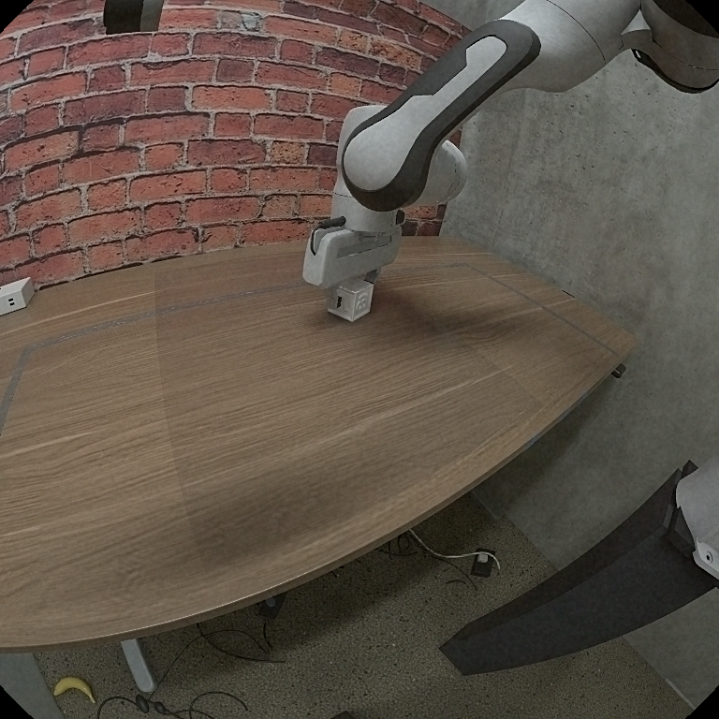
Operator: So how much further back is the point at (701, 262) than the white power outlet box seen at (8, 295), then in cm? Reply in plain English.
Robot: The point at (701, 262) sits deeper in the scene than the white power outlet box seen at (8, 295), by 6.4 cm.
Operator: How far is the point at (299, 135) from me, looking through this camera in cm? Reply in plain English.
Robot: Along the camera's viewing axis, the point at (299, 135) is 68.3 cm out.
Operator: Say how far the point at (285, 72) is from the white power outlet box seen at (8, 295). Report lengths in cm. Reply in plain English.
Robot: The direct distance between the point at (285, 72) and the white power outlet box seen at (8, 295) works out to 79.0 cm.
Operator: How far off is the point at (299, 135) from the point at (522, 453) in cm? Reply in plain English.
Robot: The real-world distance between the point at (522, 453) and the point at (299, 135) is approximately 125.3 cm.
